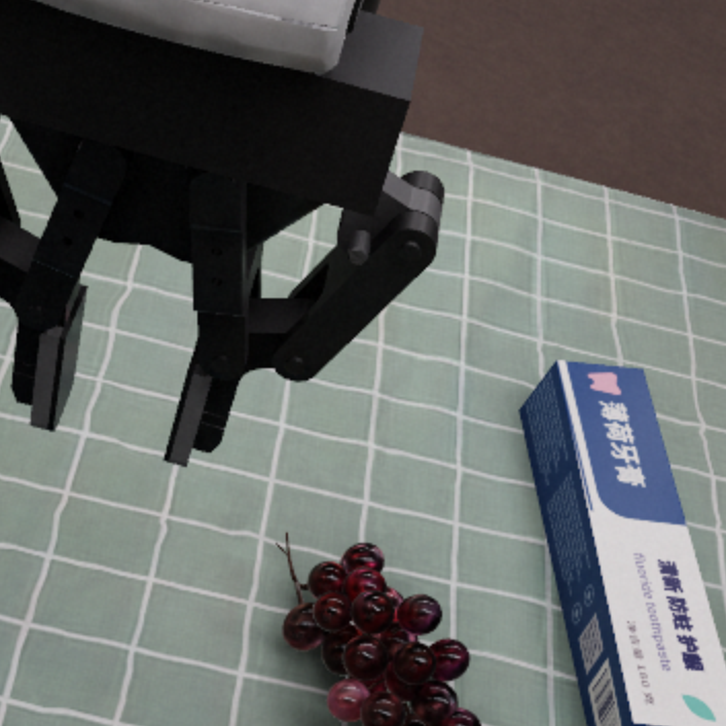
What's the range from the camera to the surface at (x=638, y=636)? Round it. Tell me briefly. It's about 0.69 m away.
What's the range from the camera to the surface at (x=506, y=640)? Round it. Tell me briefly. It's about 0.73 m away.
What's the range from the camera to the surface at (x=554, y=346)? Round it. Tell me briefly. It's about 0.89 m away.
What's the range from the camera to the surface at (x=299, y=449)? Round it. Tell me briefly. It's about 0.78 m away.
